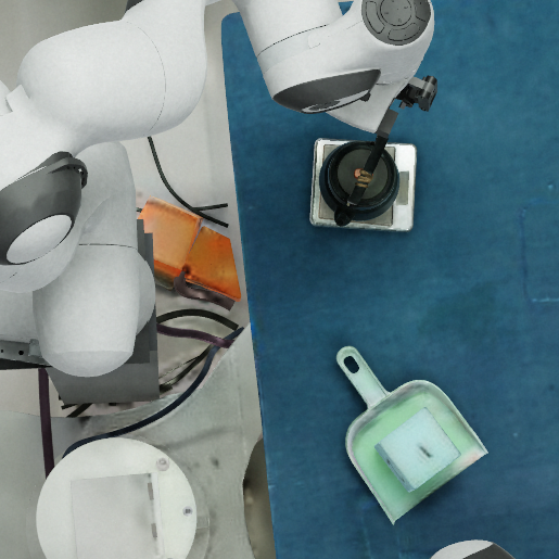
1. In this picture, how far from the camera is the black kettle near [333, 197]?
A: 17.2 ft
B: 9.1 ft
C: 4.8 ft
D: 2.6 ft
B
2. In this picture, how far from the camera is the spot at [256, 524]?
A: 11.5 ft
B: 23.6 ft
A
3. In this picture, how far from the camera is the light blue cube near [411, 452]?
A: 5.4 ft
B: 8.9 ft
B
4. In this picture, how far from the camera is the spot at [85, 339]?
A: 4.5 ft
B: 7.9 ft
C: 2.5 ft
B
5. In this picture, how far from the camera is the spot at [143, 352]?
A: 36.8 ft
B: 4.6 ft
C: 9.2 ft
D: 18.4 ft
C
